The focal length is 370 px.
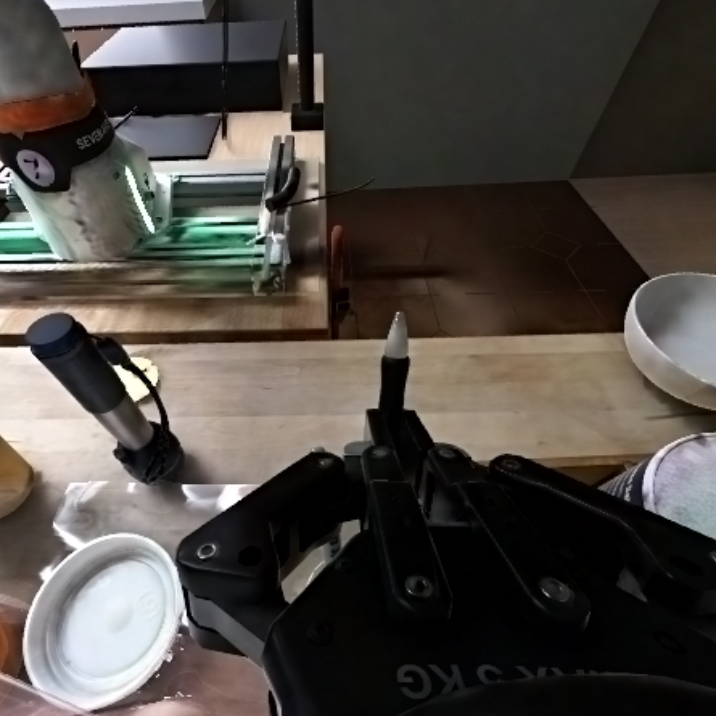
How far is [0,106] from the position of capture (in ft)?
1.136

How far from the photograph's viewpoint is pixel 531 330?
175.7 cm

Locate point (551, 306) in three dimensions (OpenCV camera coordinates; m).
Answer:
(0.845, -0.195, 1.871)

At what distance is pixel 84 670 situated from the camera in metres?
0.183

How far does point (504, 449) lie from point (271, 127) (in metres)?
0.857

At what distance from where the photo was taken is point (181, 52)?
2.956 feet

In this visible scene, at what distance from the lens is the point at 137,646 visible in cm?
19.4

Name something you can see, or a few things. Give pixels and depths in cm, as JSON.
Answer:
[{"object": "white bowl", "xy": [707, 348], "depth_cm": 40.2}, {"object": "white round container", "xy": [106, 580], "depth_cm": 21.6}, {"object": "black pen", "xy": [396, 341], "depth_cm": 15.2}]

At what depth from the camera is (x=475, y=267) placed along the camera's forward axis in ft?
6.682

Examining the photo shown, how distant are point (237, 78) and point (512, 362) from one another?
34.86 inches

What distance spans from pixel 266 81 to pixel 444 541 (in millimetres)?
1048

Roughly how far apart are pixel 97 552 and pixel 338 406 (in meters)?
0.217

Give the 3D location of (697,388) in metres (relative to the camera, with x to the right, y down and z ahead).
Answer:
(0.252, 0.030, 0.321)

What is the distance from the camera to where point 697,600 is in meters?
0.081

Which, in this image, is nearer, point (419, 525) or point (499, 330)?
point (419, 525)

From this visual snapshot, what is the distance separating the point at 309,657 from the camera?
0.186 feet

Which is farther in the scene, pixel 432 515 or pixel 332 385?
pixel 332 385

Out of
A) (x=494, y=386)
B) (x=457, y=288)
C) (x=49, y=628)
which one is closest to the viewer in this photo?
(x=49, y=628)
